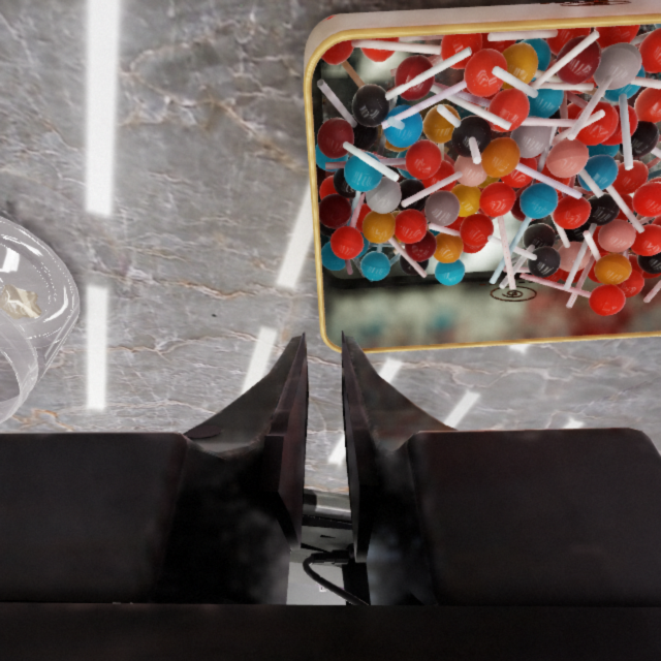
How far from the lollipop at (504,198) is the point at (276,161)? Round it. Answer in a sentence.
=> Between the point at (276,161) and the lollipop at (504,198), the distance is 9 centimetres.
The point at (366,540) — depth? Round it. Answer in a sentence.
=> From the viewpoint of this photo, the point at (366,540) is 10 centimetres away.
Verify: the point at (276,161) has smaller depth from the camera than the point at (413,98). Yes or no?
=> no
